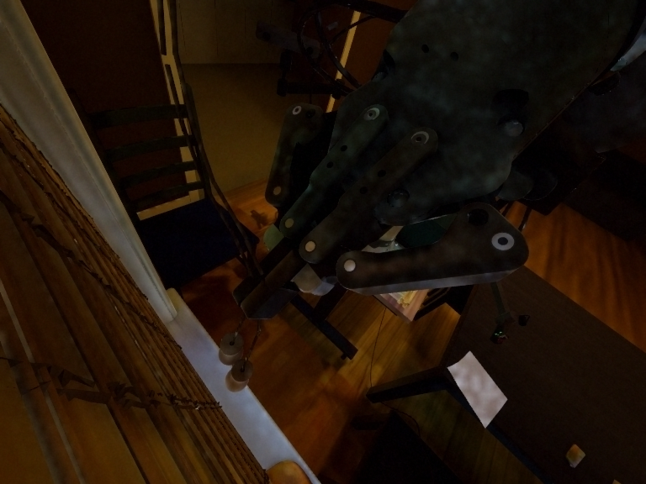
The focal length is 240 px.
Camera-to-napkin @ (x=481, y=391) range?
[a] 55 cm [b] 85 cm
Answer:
b
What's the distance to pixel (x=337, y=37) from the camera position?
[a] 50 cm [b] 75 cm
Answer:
a
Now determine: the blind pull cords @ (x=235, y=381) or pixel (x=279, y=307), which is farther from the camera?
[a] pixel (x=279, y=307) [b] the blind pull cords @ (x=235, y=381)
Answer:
b
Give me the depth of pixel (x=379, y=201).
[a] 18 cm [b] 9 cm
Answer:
b
